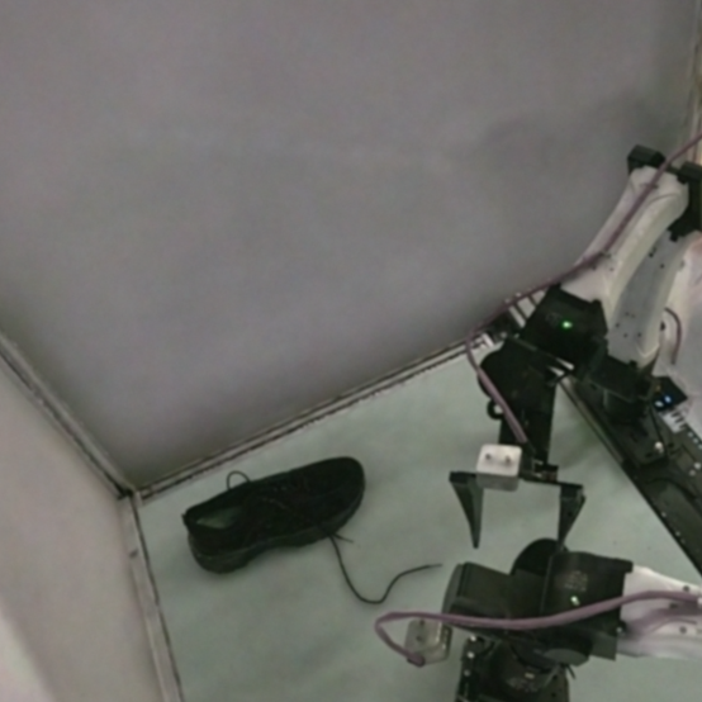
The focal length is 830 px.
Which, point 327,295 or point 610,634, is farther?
point 327,295

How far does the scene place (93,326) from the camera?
3.797ft

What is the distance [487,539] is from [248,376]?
0.46m

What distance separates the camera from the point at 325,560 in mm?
1222

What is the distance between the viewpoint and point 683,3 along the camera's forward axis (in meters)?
1.16

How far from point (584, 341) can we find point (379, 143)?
1.369 ft

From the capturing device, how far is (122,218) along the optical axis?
1.06 m

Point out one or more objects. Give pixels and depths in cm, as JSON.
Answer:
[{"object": "black shoe", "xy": [242, 534], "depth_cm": 119.3}]

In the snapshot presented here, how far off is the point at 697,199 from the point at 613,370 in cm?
27.5

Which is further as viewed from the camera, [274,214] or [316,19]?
[274,214]

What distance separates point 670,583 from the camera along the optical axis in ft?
2.13

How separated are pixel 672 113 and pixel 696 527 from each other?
63.9 centimetres

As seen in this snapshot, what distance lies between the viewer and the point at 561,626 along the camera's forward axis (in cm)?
64.7

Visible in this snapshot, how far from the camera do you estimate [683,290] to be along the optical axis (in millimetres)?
1384

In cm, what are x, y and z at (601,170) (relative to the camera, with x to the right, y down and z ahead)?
(39.9, -28.8, 132.9)

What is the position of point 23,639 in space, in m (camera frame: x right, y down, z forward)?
(-0.321, 0.283, 0.813)

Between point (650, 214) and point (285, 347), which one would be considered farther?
point (285, 347)

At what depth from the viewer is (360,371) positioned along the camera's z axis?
1.44m
